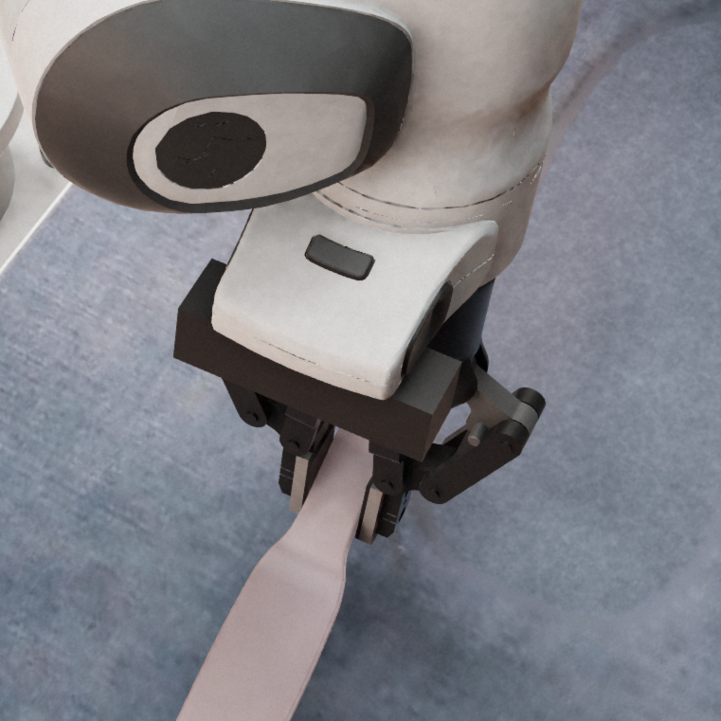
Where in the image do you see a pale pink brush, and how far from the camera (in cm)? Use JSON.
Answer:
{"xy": [276, 675], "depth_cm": 98.7}

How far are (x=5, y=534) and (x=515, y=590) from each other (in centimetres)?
20.9

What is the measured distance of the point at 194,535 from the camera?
3.524ft

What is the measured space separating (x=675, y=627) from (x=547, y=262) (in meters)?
0.168

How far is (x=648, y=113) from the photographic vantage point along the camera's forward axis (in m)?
1.145

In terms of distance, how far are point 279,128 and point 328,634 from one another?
28.9 centimetres

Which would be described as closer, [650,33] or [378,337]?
[378,337]

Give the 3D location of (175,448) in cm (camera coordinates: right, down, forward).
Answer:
(-7.6, 3.6, 108.9)

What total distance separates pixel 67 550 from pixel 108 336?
0.313 ft

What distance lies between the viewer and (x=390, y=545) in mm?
1071

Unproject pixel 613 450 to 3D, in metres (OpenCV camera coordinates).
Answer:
(0.104, 0.037, 1.086)

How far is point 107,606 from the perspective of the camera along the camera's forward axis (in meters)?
1.063

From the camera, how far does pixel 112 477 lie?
3.558ft

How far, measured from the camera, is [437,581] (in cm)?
106.5

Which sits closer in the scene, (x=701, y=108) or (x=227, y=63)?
(x=227, y=63)

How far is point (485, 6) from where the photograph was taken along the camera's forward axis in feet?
2.517

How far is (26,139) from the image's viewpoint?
5.633 ft

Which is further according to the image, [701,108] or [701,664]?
[701,108]
